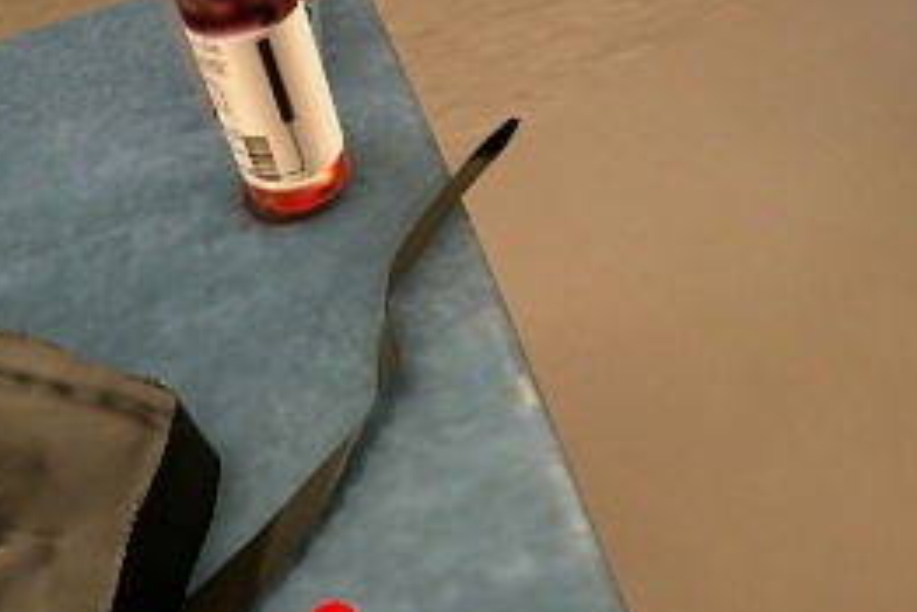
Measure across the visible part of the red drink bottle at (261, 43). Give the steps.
True size ≈ 6.3 cm
Endpoints: (199, 64), (311, 27)
Apparent size = √((311 − 199)² + (64 − 27)²) = 118 px
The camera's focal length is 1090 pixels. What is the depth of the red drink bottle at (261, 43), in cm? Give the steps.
Distance from the camera = focal length × true size ÷ apparent size = 1090 × 6.3 ÷ 118 = 58.2 cm
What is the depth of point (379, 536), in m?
0.47
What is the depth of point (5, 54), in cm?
87.4
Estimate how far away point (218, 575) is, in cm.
47.9
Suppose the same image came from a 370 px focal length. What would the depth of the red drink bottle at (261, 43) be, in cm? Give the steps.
Distance from the camera = focal length × true size ÷ apparent size = 370 × 6.3 ÷ 118 = 19.8 cm
